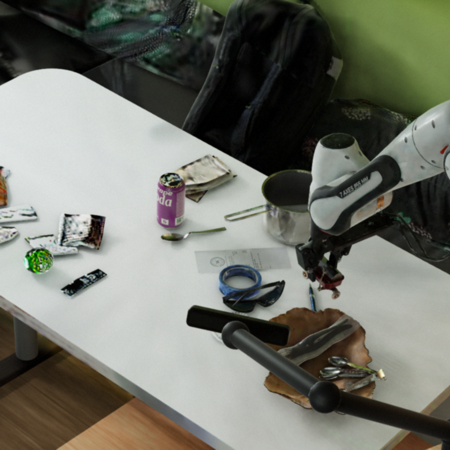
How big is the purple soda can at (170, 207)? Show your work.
True size ≈ 13.0 cm
Edge pixels: (170, 228), (171, 173)
Apparent size = sqrt((171 - 170)^2 + (228 - 173)^2) = 55 px
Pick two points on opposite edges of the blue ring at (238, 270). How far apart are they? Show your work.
True size ≈ 9.6 cm
Edge pixels: (218, 283), (258, 272)
Apparent size = sqrt((258 - 218)^2 + (283 - 272)^2) = 41 px
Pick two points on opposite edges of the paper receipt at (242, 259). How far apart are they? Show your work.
True size ≈ 21.5 cm
Edge pixels: (196, 262), (289, 257)
Apparent size = sqrt((289 - 196)^2 + (262 - 257)^2) = 93 px
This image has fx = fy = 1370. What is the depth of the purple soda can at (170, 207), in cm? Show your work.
Distance = focal length * true size / apparent size = 1370 * 13.0 / 55 = 323.8 cm
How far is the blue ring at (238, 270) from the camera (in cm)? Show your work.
Distance = focal length * true size / apparent size = 1370 * 9.6 / 41 = 320.8 cm
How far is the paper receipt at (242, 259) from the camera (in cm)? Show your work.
Distance = focal length * true size / apparent size = 1370 * 21.5 / 93 = 316.7 cm
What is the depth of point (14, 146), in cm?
343.5
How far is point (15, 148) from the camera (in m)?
3.427
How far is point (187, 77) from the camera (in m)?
4.066
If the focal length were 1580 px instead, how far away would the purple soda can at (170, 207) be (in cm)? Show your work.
Distance = focal length * true size / apparent size = 1580 * 13.0 / 55 = 373.5 cm
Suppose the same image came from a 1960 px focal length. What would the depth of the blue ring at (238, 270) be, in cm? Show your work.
Distance = focal length * true size / apparent size = 1960 * 9.6 / 41 = 458.9 cm
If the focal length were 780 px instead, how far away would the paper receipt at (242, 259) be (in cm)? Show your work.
Distance = focal length * true size / apparent size = 780 * 21.5 / 93 = 180.3 cm
